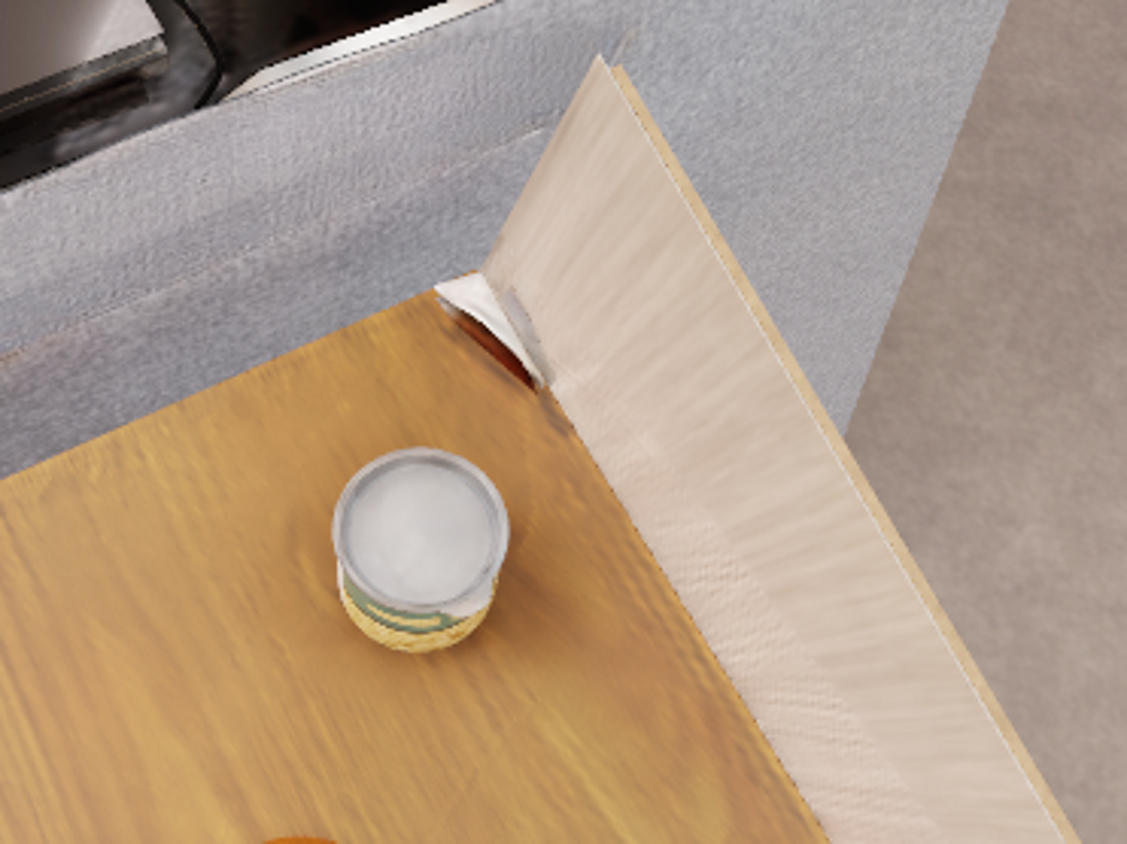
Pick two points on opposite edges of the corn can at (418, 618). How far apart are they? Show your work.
Real span ≈ 5.3 cm
Endpoints: (343, 600), (473, 631)
Span in pixels = √((473 - 343)² + (631 - 600)²) = 134 px
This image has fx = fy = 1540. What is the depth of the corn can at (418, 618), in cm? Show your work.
Depth = focal length × real span / span in pixels = 1540 × 5.3 / 134 = 60.9 cm
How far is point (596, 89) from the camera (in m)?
0.502
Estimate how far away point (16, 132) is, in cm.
69.7
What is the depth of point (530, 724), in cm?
61.3
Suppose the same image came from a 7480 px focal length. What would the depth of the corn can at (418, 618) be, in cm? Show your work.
Depth = focal length × real span / span in pixels = 7480 × 5.3 / 134 = 295.9 cm
